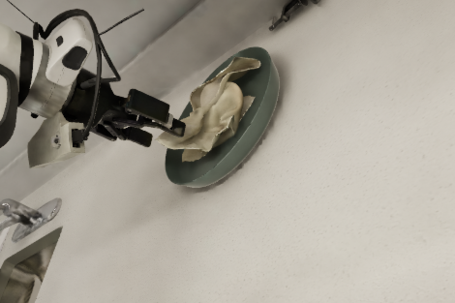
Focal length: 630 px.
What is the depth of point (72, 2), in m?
1.144
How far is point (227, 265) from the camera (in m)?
0.818
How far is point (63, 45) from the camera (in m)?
0.774
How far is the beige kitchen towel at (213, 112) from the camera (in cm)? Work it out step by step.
True span ≈ 18.7 cm
Edge pixels: (183, 152), (255, 59)
Span in pixels = √((255 - 183)² + (152 - 59)²) = 118 px
Depth = focal length × true span / span in pixels = 630 × 18.7 / 118 = 99.8 cm
